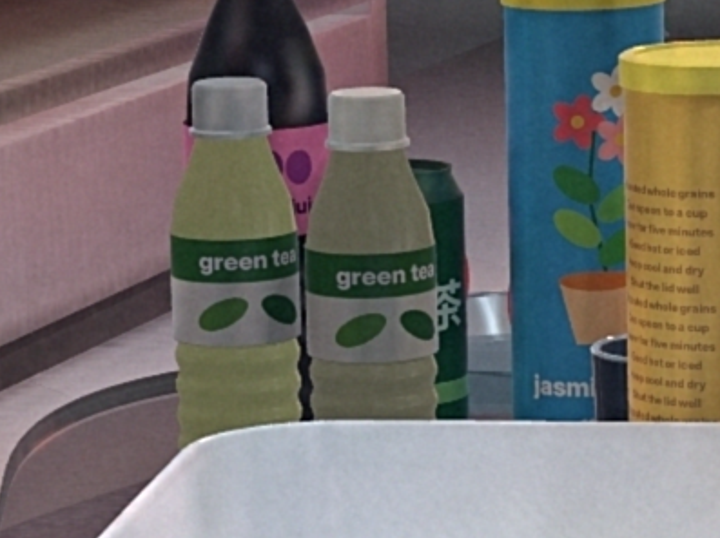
[INFO] lens-to-spot at (691, 397) distance: 1.75 m.
[INFO] camera-nearest of the spot at (443, 328) and the spot at (309, 461): The spot at (309, 461).
[INFO] estimated depth of the spot at (588, 203): 1.99 m.
